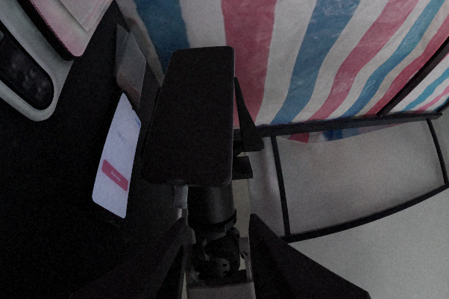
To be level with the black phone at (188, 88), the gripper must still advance 5.0 inches.
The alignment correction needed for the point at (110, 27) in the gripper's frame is 5.9 inches left and 5.7 inches up.
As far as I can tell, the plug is 6.1 inches from the camera.
